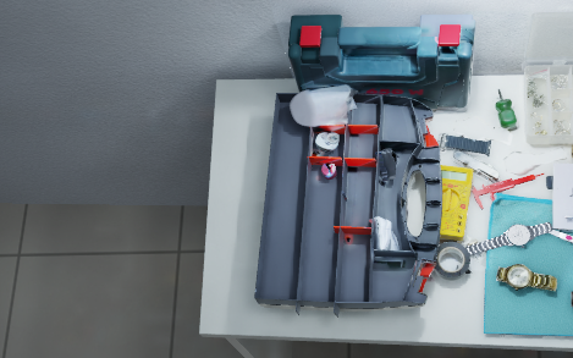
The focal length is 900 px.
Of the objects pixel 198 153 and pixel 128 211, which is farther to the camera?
pixel 128 211

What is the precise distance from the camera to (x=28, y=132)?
2.05 m

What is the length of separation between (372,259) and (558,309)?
306 mm

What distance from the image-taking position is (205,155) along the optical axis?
2.10 meters

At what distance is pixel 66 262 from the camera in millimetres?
2417

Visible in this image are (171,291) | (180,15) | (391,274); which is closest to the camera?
(391,274)

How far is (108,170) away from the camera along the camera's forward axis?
222.8 cm

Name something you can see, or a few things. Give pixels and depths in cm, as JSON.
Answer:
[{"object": "teal tool case", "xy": [397, 66], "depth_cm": 148.7}, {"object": "dark grey tool organizer", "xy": [332, 269], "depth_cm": 146.3}, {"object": "teal cloth", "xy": [533, 306], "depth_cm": 143.4}]

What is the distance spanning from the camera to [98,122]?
1.97 meters

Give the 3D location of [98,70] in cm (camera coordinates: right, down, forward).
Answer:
(-36.7, -21.2, 174.7)

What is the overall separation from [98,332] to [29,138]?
1.842ft

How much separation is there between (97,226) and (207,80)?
846mm

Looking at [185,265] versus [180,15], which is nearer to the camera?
[180,15]

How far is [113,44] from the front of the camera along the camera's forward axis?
5.422ft

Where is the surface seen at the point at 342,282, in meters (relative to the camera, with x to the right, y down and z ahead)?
(0.091, 0.168, 1.452)

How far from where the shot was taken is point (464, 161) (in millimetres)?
1542

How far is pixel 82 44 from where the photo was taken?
1661 mm

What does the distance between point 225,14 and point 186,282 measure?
99.2 cm
